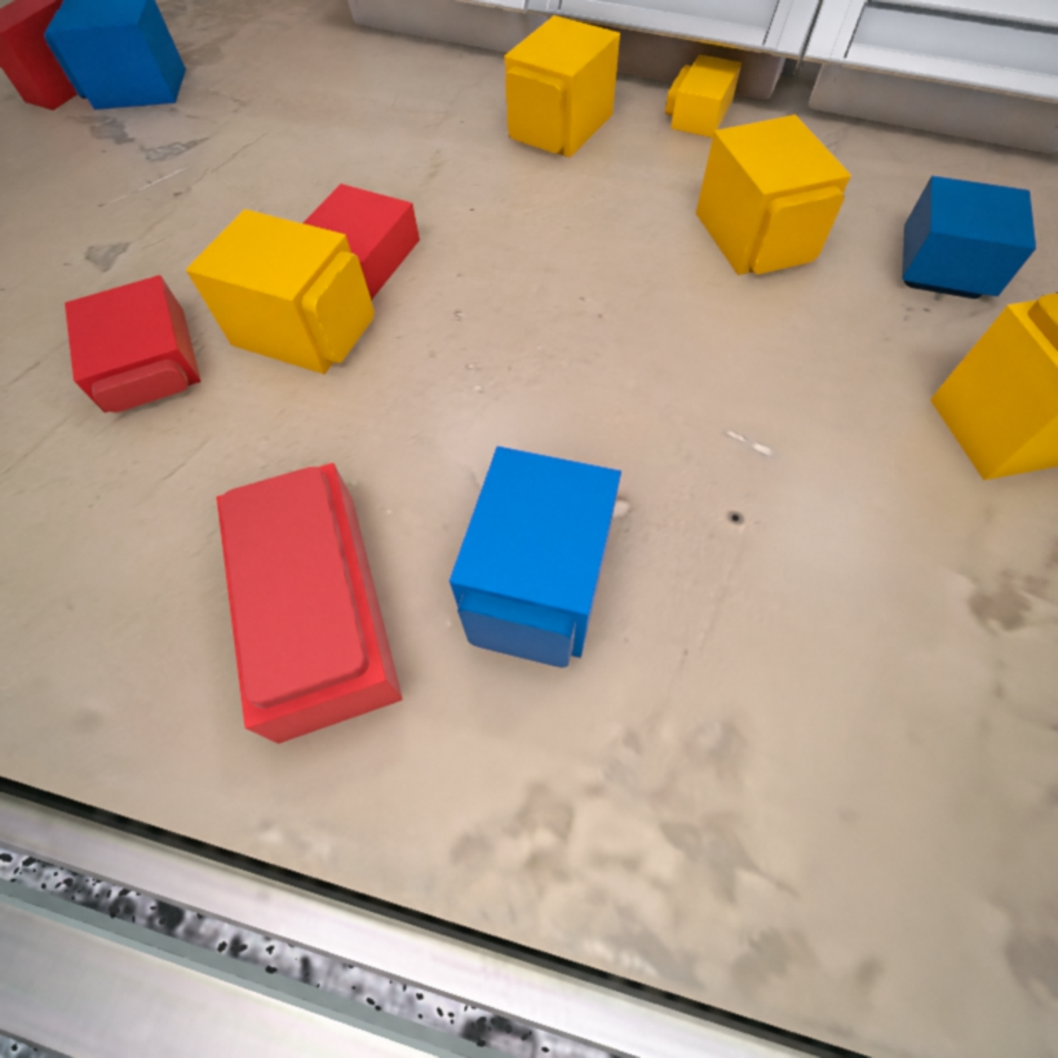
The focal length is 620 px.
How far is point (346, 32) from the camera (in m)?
0.33
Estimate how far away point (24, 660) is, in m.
0.17
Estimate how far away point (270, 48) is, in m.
0.32
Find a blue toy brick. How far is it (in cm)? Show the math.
Position in the image: (985, 232)
Opposite edges: (904, 229), (1035, 249)
Apparent size = √((1035 - 904)² + (249 - 229)²) = 133 px
True size ≈ 4.3 cm
Depth = focal length · true size / apparent size = 620 · 4.3 / 133 = 20.0 cm
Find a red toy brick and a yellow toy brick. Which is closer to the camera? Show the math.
Red toy brick: pixel (321, 626), depth ≈ 14.2 cm
Yellow toy brick: pixel (779, 197), depth ≈ 20.5 cm
Compare the depths: 14.2 < 20.5
Closer to the camera: red toy brick
